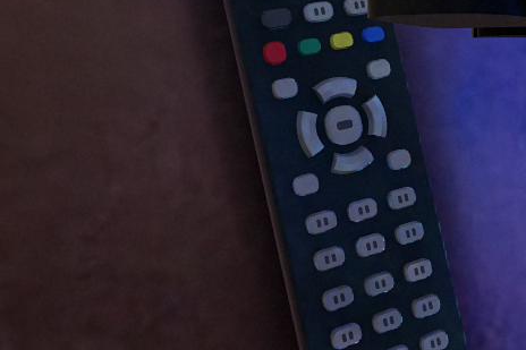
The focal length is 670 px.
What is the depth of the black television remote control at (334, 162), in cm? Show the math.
Physical size: about 4.6 cm
Opposite edges: (261, 179), (421, 144)
Size in the image = sqrt((421 - 261)^2 + (179 - 144)^2) = 164 px
Depth = focal length * physical size / size in the image = 670 * 4.6 / 164 = 18.8 cm
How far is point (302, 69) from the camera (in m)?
0.18
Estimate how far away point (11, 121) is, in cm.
16.7
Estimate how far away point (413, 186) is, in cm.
18.9
